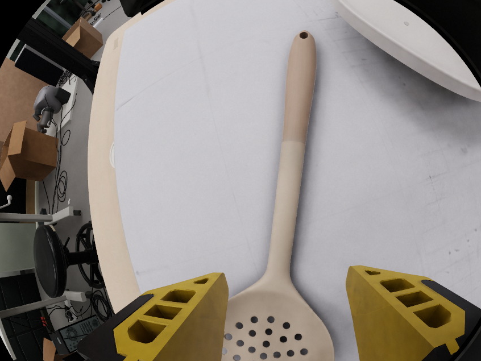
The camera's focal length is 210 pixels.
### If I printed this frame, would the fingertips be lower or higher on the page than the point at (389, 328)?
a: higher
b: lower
a

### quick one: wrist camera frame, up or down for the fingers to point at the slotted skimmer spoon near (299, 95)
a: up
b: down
a

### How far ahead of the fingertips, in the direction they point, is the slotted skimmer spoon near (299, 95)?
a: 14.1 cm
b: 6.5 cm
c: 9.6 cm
c

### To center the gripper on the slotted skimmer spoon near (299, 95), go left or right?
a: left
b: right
b

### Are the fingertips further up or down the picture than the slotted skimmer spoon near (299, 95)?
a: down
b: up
a

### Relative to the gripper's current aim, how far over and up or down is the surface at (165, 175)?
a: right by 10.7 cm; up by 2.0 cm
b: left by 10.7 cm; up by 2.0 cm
b

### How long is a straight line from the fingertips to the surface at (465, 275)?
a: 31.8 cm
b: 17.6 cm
b

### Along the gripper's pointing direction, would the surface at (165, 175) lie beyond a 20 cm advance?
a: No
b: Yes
a

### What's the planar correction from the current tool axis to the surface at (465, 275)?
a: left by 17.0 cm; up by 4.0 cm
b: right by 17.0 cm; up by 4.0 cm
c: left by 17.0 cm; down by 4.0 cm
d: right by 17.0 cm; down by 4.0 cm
d

